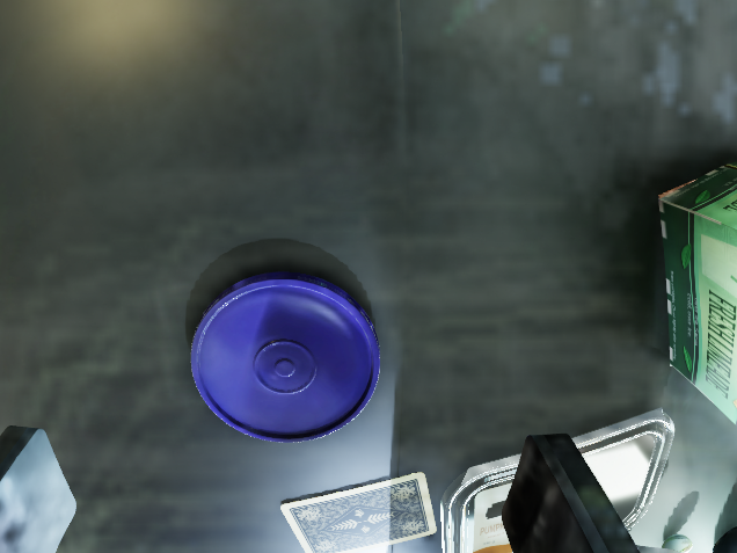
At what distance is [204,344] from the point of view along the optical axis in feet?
0.632

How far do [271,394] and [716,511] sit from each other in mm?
461

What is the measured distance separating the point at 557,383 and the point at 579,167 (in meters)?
0.116

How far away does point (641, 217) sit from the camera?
0.667 ft

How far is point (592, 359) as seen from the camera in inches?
9.00

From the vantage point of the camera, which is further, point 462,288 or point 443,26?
point 462,288

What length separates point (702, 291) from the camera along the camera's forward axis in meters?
0.184

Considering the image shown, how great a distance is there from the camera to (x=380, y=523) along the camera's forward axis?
0.825ft

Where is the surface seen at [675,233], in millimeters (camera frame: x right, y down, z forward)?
(157, -27, 194)

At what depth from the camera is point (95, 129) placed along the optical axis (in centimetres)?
16.0

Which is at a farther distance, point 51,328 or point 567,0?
point 51,328

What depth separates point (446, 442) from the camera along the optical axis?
23.5 centimetres

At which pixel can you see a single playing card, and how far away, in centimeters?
(408, 501), 24.7 centimeters

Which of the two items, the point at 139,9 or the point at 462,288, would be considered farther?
the point at 462,288

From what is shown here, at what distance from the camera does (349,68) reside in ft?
0.550

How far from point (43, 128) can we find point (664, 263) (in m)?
0.315

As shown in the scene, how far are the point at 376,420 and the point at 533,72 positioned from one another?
0.604 feet

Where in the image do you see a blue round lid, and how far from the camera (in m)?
(304, 330), 0.196 m

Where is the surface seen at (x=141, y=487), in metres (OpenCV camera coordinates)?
(-0.136, 0.125, 0.225)
